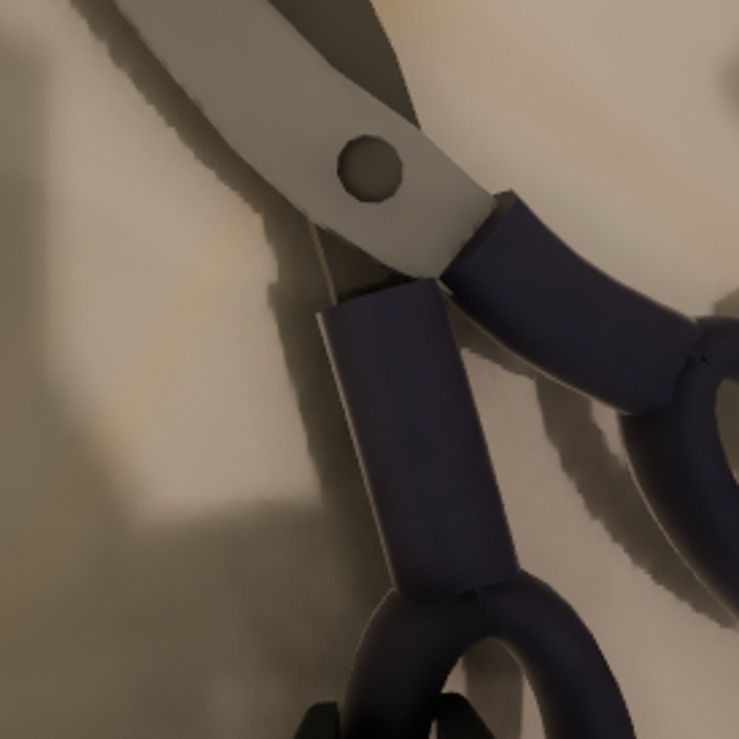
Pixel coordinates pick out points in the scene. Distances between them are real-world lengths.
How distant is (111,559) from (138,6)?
0.230 feet

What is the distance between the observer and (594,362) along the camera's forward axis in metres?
0.104

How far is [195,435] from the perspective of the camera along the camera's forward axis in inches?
4.69

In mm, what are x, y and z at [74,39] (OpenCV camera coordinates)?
(-40, -45, 113)

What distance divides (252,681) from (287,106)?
7.8cm

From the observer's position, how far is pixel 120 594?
117 millimetres

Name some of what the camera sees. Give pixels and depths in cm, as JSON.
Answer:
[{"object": "purple handled scissors", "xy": [324, 79], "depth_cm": 9.8}]

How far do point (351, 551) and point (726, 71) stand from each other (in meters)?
0.104

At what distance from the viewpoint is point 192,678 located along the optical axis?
0.393ft

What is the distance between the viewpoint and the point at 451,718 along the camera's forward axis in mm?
93

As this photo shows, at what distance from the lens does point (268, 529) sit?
12.2 cm

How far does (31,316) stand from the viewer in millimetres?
112

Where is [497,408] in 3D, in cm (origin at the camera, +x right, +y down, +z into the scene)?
(2.0, 0.6, 13.3)

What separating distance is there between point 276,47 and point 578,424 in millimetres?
76

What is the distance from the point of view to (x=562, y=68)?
13.5cm
